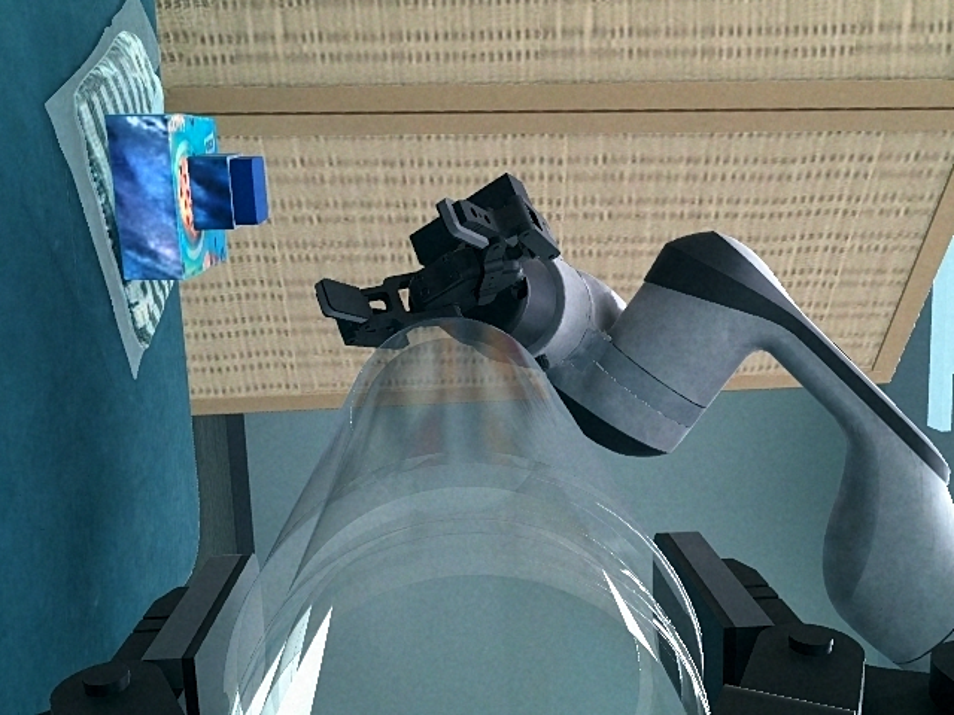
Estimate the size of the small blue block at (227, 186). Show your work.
Actual span ~ 6.4 cm
Endpoints: (224, 153), (231, 229)
Apparent span = sqrt((231 - 224)**2 + (229 - 153)**2) = 76 px
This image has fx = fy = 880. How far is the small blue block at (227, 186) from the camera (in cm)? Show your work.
Distance from the camera = focal length * actual span / apparent span = 880 * 6.4 / 76 = 74.1 cm
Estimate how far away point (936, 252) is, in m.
1.19
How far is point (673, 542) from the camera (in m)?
0.14
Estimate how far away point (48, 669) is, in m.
0.60
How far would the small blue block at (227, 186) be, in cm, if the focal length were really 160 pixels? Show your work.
Distance from the camera = focal length * actual span / apparent span = 160 * 6.4 / 76 = 13.5 cm
